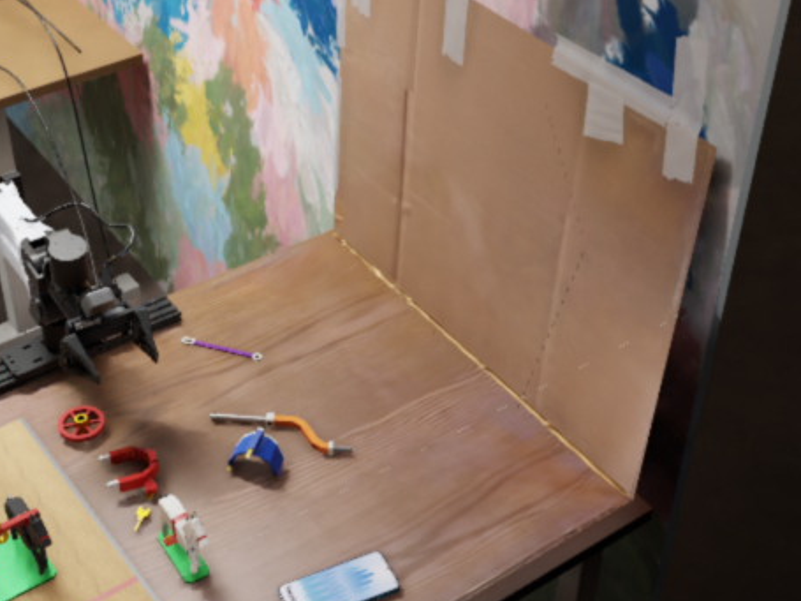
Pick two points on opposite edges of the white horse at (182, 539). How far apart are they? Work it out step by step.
Real size ≈ 12.9 cm
Edge pixels: (163, 493), (200, 579)
Size in pixels = √((200 - 163)² + (579 - 493)²) = 94 px
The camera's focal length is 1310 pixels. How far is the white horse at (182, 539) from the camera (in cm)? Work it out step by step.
Depth = focal length · real size / size in pixels = 1310 · 12.9 / 94 = 179.8 cm
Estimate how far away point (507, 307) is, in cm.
207.5
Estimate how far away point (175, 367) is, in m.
2.171
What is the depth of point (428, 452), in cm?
202.4
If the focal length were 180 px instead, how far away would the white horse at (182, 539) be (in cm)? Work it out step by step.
Depth = focal length · real size / size in pixels = 180 · 12.9 / 94 = 24.7 cm
